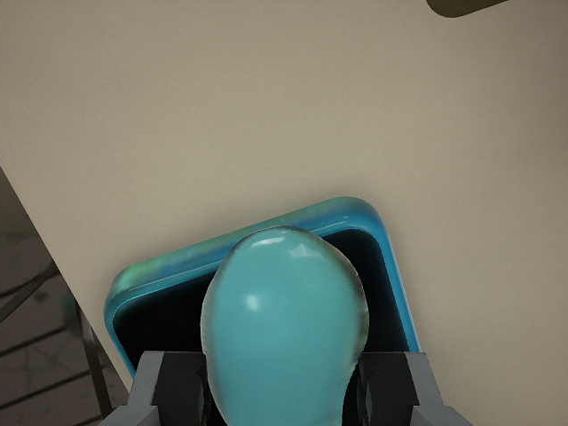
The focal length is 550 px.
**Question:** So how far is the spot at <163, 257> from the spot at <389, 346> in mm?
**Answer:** about 65 millimetres

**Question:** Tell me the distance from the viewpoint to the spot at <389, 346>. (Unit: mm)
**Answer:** about 150 millimetres

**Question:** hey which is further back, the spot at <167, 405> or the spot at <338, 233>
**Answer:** the spot at <338, 233>

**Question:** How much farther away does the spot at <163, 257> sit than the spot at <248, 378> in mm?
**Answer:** about 23 millimetres

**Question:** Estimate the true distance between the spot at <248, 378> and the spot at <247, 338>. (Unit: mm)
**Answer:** about 11 millimetres

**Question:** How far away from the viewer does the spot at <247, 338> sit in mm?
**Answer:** about 117 millimetres

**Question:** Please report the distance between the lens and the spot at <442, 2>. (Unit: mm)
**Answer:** about 128 millimetres

